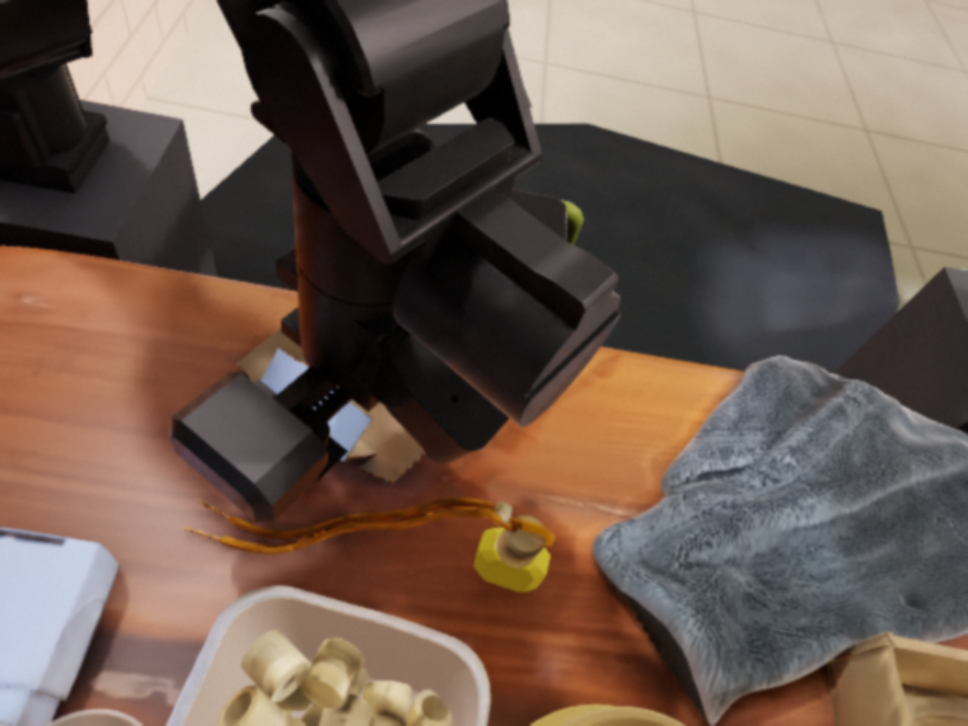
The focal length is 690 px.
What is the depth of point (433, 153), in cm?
22.3
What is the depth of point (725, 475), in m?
0.43
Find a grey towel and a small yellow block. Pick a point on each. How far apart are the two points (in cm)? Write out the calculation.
Grey towel: pixel (873, 483), depth ≈ 41.9 cm
Small yellow block: pixel (516, 581), depth ≈ 36.2 cm
Difference in the image plane ≈ 22.3 cm
Depth difference = 41.9 - 36.2 = 5.7 cm
Distance = √(difference in the image plane² + depth difference²) = √(22.3² + 5.7²) = 23.0 cm
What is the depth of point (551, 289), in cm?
21.1
